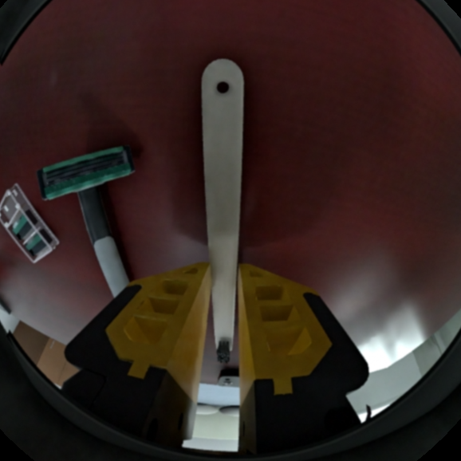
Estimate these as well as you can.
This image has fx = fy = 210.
Input: How far off are the gripper fingertips from the clear cartridge pack at pixel <10, 202>? Tell me briefly.
Output: About 154mm straight-line.
